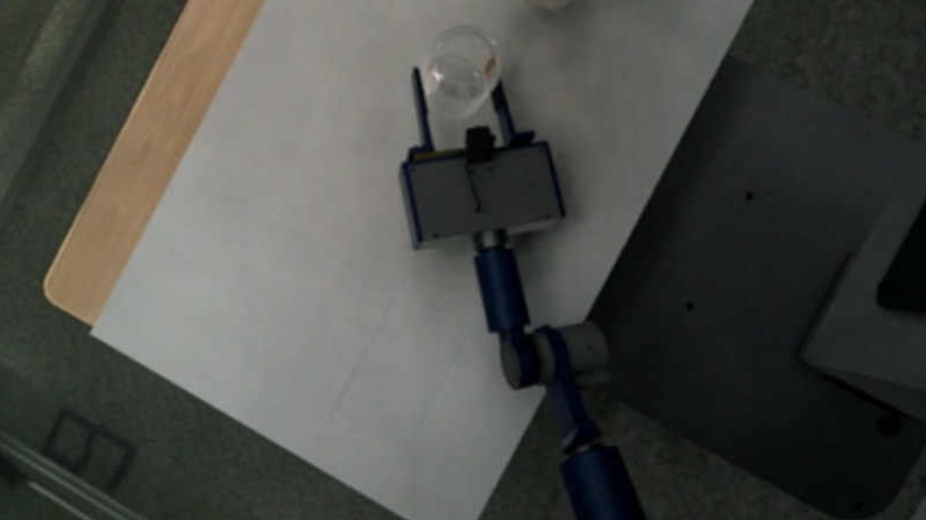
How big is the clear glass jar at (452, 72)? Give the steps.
Physical size ≈ 8.1 cm
Edge pixels: (420, 72), (500, 72)
Size in pixels = 500 − 420 = 80 px
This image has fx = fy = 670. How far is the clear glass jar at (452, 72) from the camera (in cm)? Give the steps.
Depth = focal length × physical size / size in pixels = 670 × 8.1 / 80 = 67.8 cm
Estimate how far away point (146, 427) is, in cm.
142.2
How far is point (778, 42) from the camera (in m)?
1.313
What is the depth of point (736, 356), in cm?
94.7
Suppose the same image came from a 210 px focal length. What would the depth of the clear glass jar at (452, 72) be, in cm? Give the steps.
Depth = focal length × physical size / size in pixels = 210 × 8.1 / 80 = 21.3 cm
